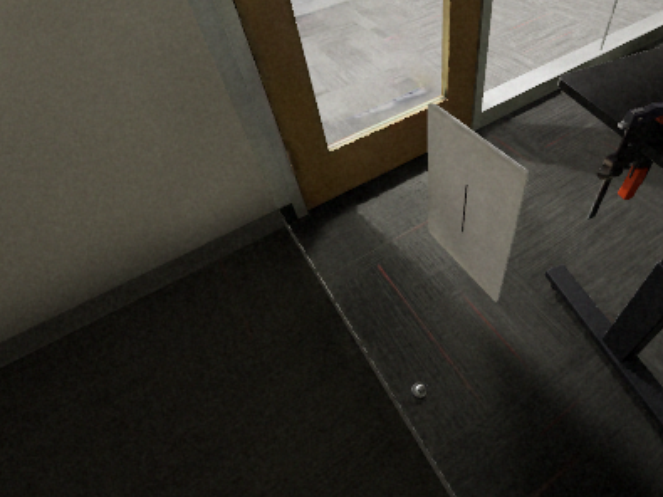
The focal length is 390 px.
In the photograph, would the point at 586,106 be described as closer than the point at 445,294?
Yes

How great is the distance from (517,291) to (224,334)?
1033 mm

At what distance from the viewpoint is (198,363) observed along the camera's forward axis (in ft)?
4.738

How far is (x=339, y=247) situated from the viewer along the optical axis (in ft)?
5.269

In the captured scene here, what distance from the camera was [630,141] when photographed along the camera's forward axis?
0.537 m

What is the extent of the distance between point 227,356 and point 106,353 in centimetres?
43.2

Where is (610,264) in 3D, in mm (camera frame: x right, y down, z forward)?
(1015, 56, 1302)

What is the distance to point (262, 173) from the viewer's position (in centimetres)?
150.8

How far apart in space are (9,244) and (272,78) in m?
0.897

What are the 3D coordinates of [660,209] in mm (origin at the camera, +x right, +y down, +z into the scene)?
(1324, -157, 1382)

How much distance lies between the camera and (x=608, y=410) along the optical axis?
106.4cm

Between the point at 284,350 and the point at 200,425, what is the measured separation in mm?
304

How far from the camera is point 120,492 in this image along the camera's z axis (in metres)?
1.268

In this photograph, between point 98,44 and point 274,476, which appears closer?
point 98,44

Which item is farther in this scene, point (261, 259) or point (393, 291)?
point (261, 259)

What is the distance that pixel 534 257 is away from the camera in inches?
54.56

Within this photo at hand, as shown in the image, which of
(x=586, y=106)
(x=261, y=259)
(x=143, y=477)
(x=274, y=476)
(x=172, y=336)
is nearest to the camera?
(x=586, y=106)

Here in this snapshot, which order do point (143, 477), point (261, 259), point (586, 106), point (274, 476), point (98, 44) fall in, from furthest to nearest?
point (261, 259)
point (143, 477)
point (274, 476)
point (98, 44)
point (586, 106)

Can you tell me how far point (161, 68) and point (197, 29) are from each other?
0.144 m

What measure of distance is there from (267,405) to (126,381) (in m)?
0.490

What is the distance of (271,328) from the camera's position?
1461 mm

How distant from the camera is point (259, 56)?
1.205 meters

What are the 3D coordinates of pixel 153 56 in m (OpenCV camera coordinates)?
(-0.466, -0.525, 1.091)
